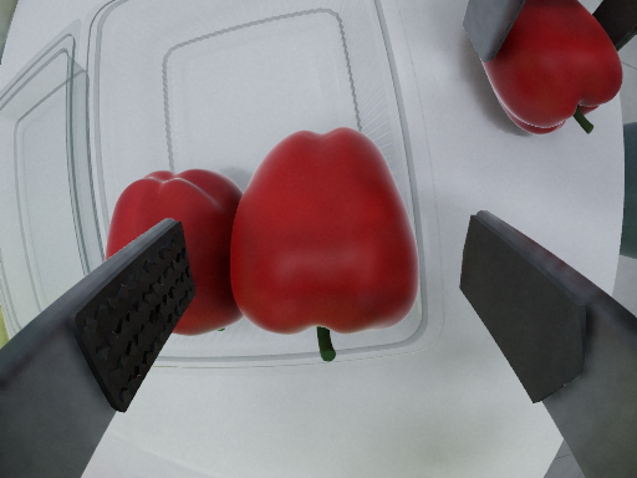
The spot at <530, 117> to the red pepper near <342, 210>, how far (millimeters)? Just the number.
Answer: 110
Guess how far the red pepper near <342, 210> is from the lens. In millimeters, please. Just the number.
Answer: 106
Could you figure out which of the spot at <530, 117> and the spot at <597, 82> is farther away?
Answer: spot at <530, 117>
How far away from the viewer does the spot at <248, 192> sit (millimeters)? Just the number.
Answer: 121
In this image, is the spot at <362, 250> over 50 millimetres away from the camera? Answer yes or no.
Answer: yes
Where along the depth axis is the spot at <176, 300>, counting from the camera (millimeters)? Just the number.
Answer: 82
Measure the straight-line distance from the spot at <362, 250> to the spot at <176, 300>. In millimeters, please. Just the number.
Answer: 59
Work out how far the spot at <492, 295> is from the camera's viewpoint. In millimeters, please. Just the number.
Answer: 72
